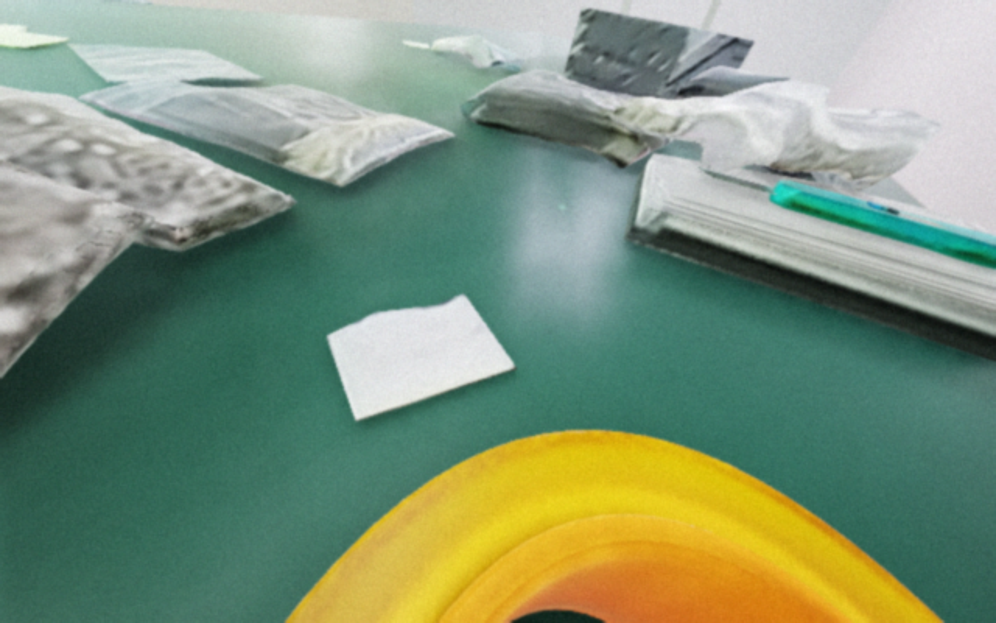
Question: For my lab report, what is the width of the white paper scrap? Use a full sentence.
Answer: The physical width of the white paper scrap comes out to 6.0 cm.

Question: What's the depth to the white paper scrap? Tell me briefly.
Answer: The depth of the white paper scrap is 12.9 cm.

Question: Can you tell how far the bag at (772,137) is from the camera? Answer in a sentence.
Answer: The distance between the camera and the bag at (772,137) comes out to 24.7 cm.

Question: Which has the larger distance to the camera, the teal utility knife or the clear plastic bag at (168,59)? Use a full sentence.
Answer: When the teal utility knife and the clear plastic bag at (168,59) are compared by camera distance, the farther is the clear plastic bag.

